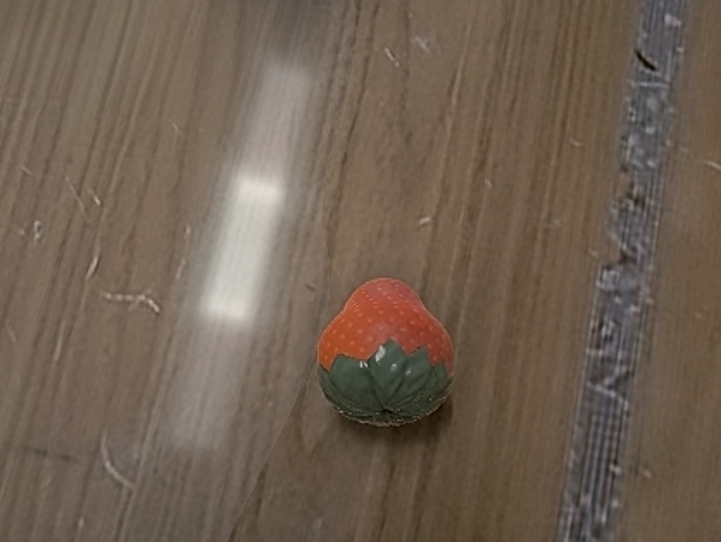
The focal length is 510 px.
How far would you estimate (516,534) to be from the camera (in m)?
0.169

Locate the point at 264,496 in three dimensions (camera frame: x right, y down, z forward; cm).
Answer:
(-3.3, 7.8, 16.8)

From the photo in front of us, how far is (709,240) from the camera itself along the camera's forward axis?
198 mm

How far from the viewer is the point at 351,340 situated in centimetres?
14.5

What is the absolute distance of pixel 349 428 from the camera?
0.175m

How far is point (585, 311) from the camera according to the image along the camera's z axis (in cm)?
18.9

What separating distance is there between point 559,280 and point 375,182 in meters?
0.078

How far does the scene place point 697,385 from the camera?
0.605ft

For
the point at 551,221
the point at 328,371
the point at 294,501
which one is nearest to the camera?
the point at 328,371

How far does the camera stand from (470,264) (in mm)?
191

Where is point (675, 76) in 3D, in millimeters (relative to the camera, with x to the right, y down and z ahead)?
(126, -76, 214)

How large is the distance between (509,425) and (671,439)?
0.059m

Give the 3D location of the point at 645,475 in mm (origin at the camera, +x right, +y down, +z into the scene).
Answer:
(102, 74, 176)

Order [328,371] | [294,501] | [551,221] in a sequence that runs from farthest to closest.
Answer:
[551,221] → [294,501] → [328,371]

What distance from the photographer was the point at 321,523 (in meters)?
0.167

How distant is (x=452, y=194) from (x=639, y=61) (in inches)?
3.76

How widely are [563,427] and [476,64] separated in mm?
143

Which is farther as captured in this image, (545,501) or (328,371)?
(545,501)

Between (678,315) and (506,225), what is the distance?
7.2 centimetres

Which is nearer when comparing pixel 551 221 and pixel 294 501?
pixel 294 501

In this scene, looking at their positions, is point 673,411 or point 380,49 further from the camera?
point 380,49

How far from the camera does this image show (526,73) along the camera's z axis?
0.211 m

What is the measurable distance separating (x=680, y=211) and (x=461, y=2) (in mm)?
119
